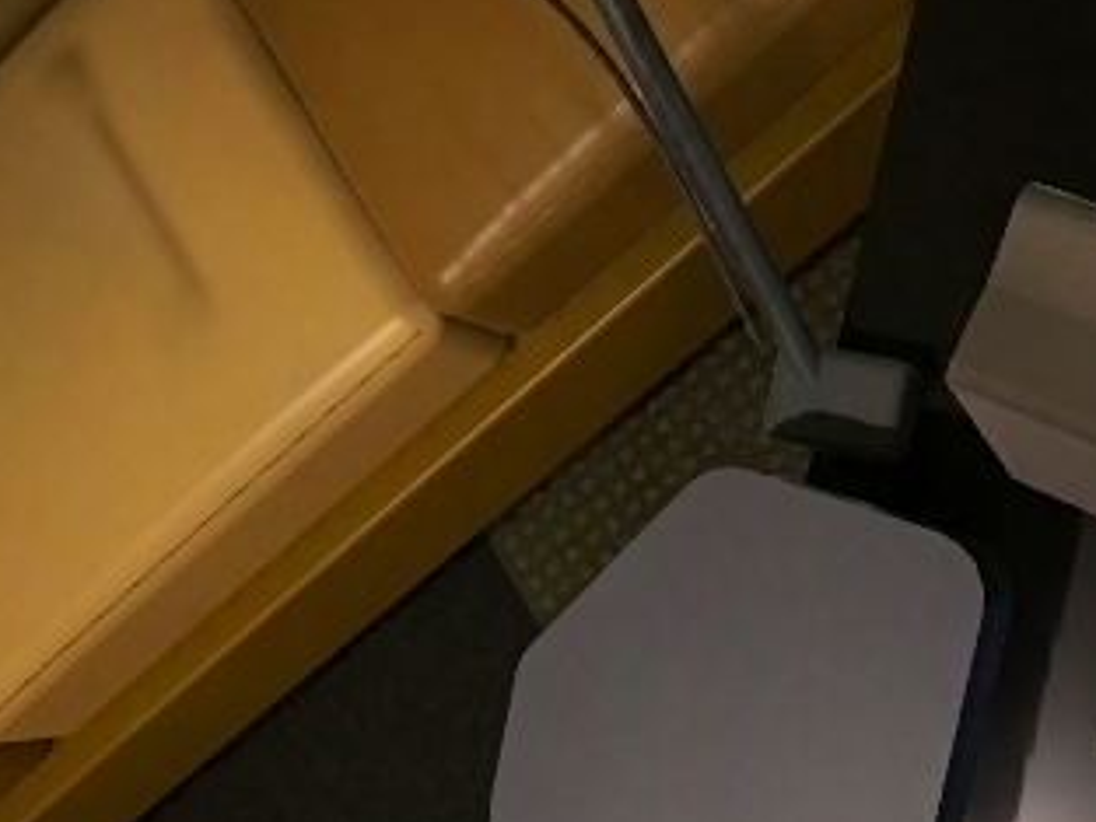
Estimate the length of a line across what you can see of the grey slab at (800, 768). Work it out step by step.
Physical size ≈ 18.4 cm
Endpoints: (511, 702), (966, 807)
Size in pixels = √((966 − 511)² + (807 − 702)²) = 467 px
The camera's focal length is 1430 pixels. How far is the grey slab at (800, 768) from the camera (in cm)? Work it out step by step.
Depth = focal length × physical size ÷ size in pixels = 1430 × 18.4 ÷ 467 = 56.3 cm
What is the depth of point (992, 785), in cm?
61.0
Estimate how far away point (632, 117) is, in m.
1.03
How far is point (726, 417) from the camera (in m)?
1.45
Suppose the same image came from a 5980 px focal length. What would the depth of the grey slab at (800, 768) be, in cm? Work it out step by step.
Depth = focal length × physical size ÷ size in pixels = 5980 × 18.4 ÷ 467 = 235.6 cm
